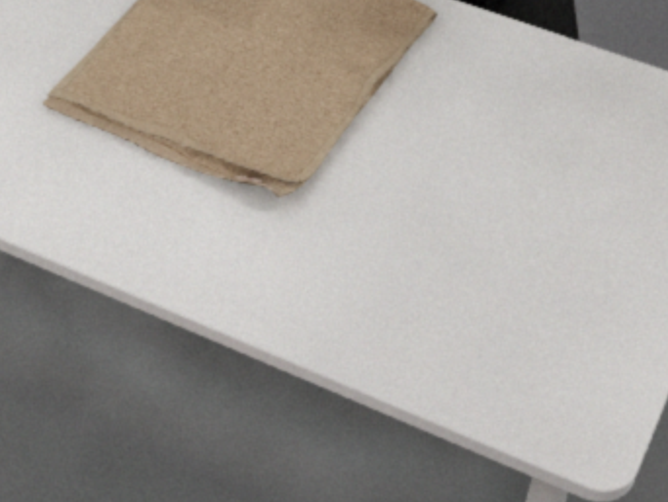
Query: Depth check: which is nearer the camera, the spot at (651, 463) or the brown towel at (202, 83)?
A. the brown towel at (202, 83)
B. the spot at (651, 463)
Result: A
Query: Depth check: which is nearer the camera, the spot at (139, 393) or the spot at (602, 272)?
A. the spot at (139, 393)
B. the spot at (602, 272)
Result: B
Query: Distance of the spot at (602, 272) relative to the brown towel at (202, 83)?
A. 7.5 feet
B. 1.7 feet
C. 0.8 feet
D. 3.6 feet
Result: B
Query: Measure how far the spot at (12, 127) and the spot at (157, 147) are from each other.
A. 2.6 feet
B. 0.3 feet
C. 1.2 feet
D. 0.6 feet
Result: D
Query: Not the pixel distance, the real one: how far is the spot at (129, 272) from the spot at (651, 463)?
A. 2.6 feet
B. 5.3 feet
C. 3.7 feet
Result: C
